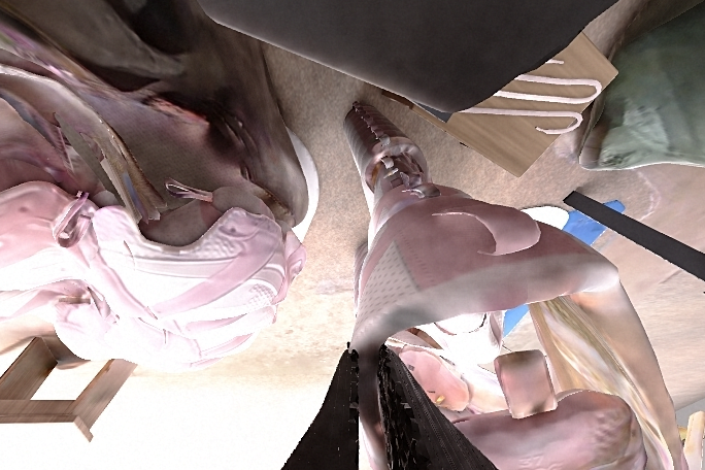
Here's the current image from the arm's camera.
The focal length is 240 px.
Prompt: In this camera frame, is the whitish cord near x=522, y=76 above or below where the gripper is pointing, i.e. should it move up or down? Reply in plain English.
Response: Up, in the camera frame.

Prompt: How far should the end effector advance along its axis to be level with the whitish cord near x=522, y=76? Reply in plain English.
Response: That'd be 29.8 cm.

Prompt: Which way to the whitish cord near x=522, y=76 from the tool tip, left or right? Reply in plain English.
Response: Right, no doubt.

